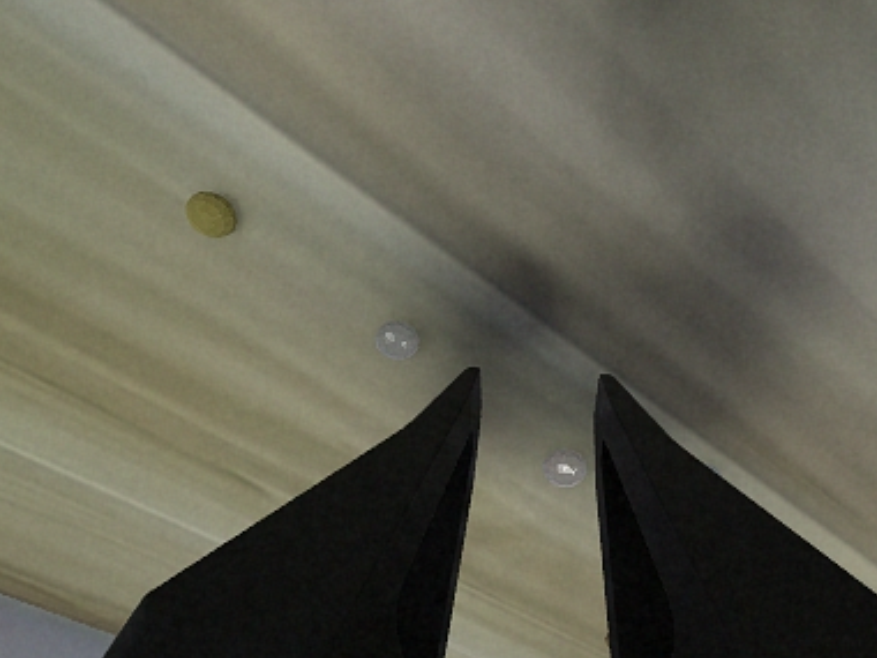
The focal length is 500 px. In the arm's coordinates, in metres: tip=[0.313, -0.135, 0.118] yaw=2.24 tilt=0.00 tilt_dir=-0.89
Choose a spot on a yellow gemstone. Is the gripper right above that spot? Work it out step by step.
Yellow gemstone: at (213, 213)
Going straight down, the gripper lands at: (540, 332)
Error right in the picture ≈ -0.077 m
Error up in the picture ≈ 0.034 m
Picture right, in the arm's axes = (cos(yaw), sin(yaw)) = (cos(2.24), sin(2.24)) = (-0.620, 0.784)
Picture up, in the arm's axes = (-sin(yaw), cos(yaw)) = (-0.784, -0.620)
Move = error right × picture right + error up × picture up = -0.077 × (-0.620, 0.784) + 0.034 × (-0.784, -0.620) = (0.021, -0.081) m
Goal = tip + move = (0.313, -0.135) + (0.021, -0.081) = (0.334, -0.216) m
Distance to move = √(0.021² + (-0.081)²) = 0.084 m
Lined up (within 0.02 m)? 0.084 ≥ 0.02, so no
